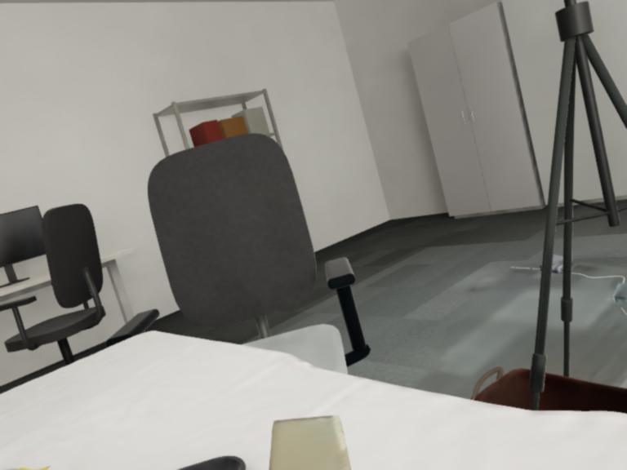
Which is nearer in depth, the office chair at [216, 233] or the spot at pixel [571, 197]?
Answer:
The spot at pixel [571, 197].
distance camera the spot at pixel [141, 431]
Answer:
0.59 m.
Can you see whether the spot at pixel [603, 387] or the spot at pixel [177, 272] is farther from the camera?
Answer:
The spot at pixel [177, 272].
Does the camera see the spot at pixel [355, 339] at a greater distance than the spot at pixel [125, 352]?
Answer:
Yes.
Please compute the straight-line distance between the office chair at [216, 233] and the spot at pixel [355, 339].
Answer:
0.53 m.
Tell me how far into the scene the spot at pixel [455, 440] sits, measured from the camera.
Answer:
0.41 m.
